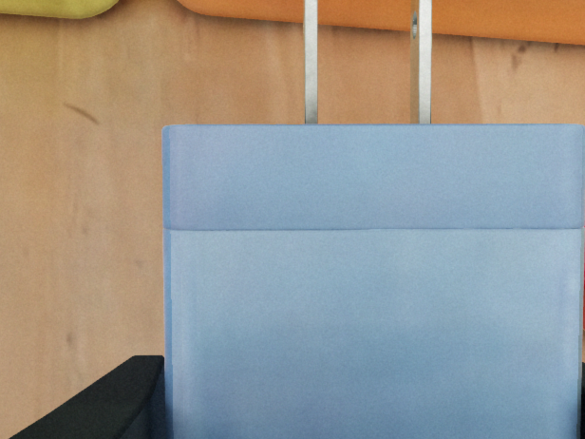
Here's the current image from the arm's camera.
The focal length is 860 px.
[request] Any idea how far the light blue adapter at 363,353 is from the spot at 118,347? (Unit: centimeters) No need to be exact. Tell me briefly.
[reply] Roughly 18cm.
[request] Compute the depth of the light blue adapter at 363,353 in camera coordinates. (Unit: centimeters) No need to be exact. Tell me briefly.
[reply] Estimated at 9cm.
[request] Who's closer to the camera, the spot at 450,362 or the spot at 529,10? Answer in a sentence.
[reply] The closer one is the spot at 450,362.
